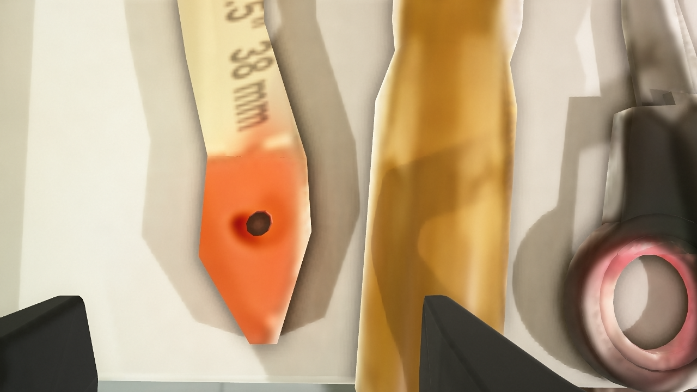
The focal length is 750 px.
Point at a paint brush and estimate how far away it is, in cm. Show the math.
Location: (244, 181)
Opposite edges: (205, 173), (307, 165)
Span in the image = √((307 − 205)² + (173 − 165)²) = 102 px
Real span ≈ 2.0 cm
Distance = focal length × real span ÷ span in the image = 750 × 2.0 ÷ 102 = 14.7 cm
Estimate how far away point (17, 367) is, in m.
0.071
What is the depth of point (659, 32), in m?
0.166
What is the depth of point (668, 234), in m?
0.157
